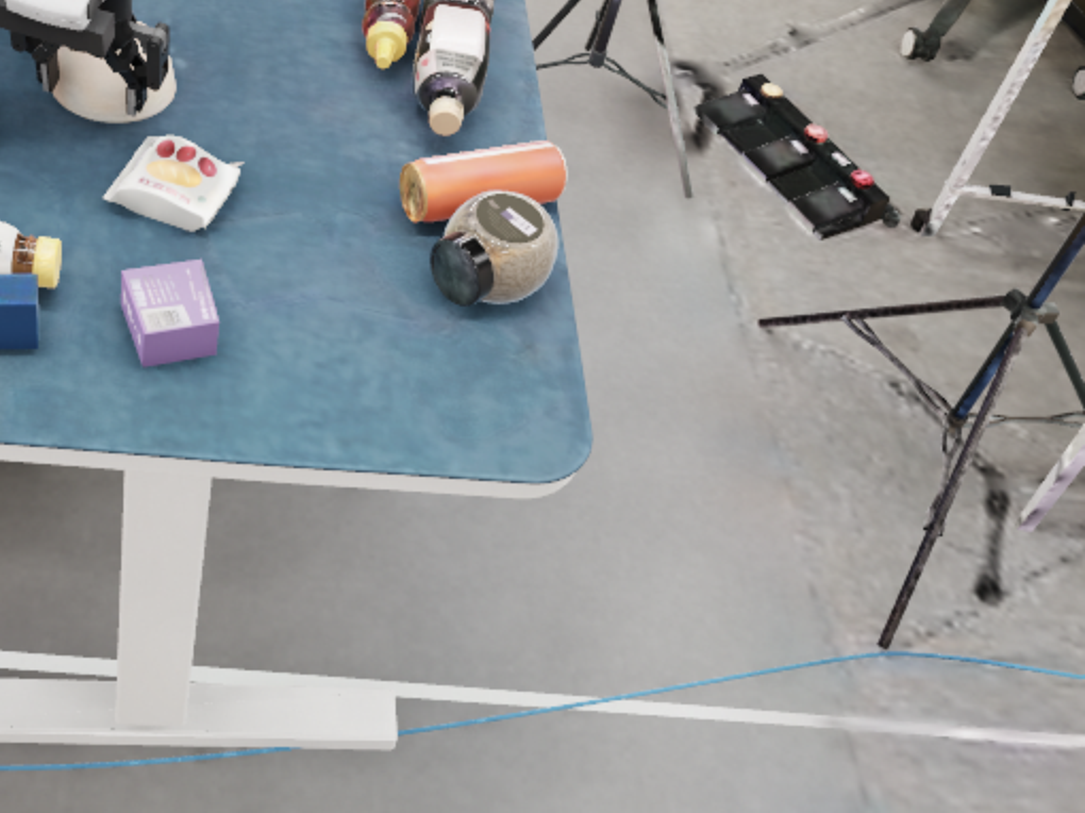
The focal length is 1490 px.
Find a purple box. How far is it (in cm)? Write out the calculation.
Position in the image: (181, 326)
Opposite edges: (161, 264), (178, 361)
Apparent span = sqrt((178 - 161)**2 + (361 - 264)**2) = 98 px
Physical span ~ 8.1 cm
Distance from the camera = focal length * physical span / apparent span = 1490 * 8.1 / 98 = 123.2 cm
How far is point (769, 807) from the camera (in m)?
1.818
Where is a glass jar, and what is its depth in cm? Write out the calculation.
Position in the image: (503, 230)
Opposite edges: (477, 195), (536, 290)
Apparent span = sqrt((536 - 477)**2 + (290 - 195)**2) = 112 px
Physical span ~ 9.5 cm
Distance from the camera = focal length * physical span / apparent span = 1490 * 9.5 / 112 = 126.4 cm
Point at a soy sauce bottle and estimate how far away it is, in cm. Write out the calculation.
Position in the image: (443, 41)
Opposite edges: (419, 31), (489, 41)
Apparent span = sqrt((489 - 419)**2 + (41 - 31)**2) = 71 px
Physical span ~ 6.9 cm
Distance from the camera = focal length * physical span / apparent span = 1490 * 6.9 / 71 = 144.8 cm
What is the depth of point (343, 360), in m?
1.216
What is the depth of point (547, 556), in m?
2.015
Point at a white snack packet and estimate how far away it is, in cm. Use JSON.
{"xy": [175, 194], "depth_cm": 127.1}
